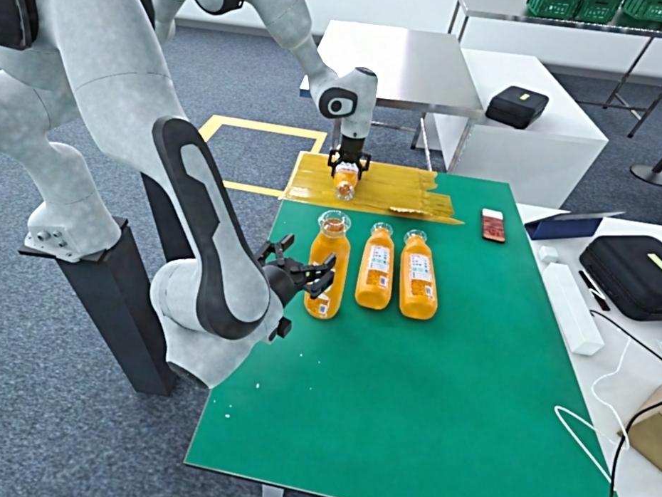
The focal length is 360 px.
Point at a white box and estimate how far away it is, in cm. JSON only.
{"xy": [563, 284], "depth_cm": 97.0}
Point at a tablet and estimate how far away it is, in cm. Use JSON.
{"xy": [559, 228], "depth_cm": 115.2}
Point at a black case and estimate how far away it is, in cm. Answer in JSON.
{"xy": [656, 280], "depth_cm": 93.4}
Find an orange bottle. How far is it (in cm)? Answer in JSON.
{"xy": [376, 275], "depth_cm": 92.0}
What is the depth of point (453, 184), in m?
1.344
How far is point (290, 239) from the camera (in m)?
0.696
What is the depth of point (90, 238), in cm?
87.5
